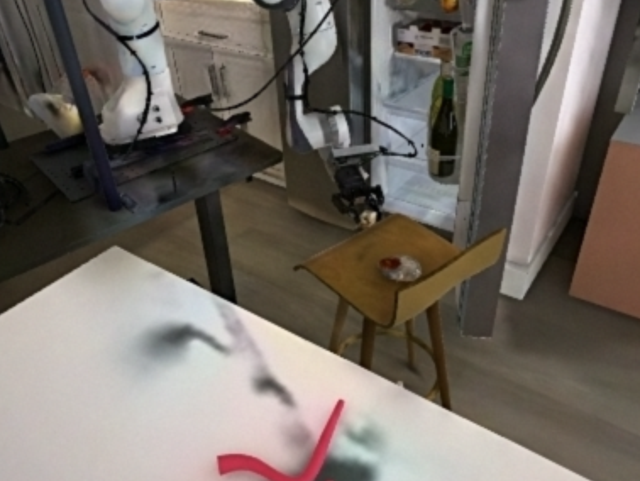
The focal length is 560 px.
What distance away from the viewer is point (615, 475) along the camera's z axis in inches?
61.21

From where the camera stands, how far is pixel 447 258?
56.12 inches

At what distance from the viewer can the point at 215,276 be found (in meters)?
1.86

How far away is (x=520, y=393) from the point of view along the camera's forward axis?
1795mm

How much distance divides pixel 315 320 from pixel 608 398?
100.1cm

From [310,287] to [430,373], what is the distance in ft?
2.04

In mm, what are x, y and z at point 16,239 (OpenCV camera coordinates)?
(-630, -2, 1167)

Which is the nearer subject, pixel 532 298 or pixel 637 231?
pixel 637 231

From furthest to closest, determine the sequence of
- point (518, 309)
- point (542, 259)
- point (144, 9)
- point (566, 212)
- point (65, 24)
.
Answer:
point (566, 212) > point (542, 259) > point (518, 309) > point (144, 9) > point (65, 24)

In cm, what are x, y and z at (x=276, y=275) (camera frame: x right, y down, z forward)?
(-18.0, 14.5, 234.7)

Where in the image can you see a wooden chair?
[358,268]

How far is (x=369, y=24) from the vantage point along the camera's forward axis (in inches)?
81.68

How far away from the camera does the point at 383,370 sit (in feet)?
6.23

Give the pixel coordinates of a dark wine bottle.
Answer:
(442,122)

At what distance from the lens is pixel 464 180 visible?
159.4 cm

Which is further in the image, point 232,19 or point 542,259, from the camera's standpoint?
point 232,19

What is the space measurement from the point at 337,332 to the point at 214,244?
1.571 ft

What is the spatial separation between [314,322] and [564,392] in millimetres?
876

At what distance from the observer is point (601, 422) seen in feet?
5.56
